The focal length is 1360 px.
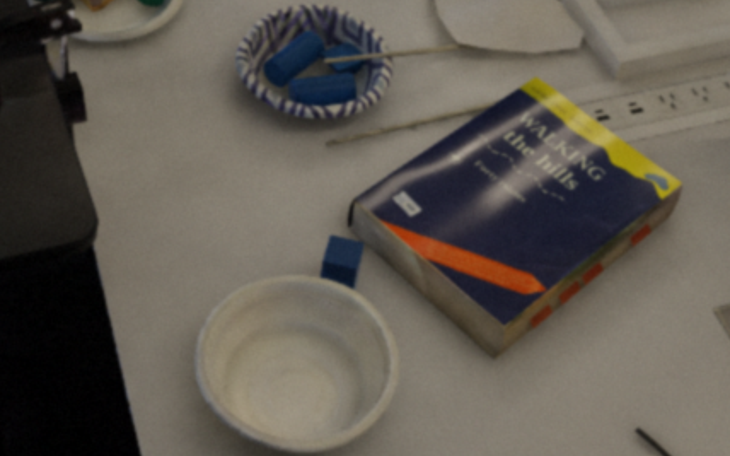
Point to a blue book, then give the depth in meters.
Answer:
(459,226), 1.170 meters

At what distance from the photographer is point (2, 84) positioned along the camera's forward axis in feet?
3.560

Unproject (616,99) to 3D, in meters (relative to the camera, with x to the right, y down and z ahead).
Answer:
(0.251, -0.128, 1.353)

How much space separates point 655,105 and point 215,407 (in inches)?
22.88

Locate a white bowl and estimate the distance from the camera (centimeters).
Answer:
[287, 395], 109.5 centimeters

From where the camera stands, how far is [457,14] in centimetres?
137.7

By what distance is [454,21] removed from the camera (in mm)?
1368

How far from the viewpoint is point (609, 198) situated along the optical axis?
3.952 ft

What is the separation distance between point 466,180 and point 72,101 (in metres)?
0.347

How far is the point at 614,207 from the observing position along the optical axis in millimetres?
1198

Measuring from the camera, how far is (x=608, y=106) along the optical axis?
1.345 meters

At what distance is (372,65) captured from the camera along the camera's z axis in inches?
51.80

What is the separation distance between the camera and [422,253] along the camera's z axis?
114.8 cm

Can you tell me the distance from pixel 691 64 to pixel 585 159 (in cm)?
24.2

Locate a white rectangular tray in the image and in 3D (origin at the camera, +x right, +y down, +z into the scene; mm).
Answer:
(662, 31), at (311, -205, 1411)

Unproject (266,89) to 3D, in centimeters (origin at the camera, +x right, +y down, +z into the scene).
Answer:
(-9.1, -12.8, 125.6)
